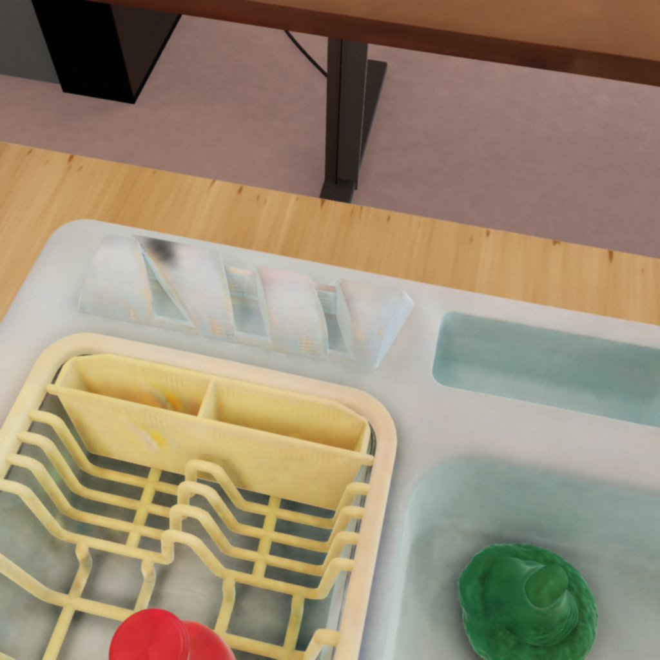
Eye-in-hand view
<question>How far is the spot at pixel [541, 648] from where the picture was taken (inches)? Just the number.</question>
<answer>10.0</answer>
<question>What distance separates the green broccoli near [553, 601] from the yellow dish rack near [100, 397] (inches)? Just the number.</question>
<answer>6.6</answer>
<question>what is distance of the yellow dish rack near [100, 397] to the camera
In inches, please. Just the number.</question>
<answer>10.2</answer>
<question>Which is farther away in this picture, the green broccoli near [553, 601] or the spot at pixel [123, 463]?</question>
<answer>spot at pixel [123, 463]</answer>
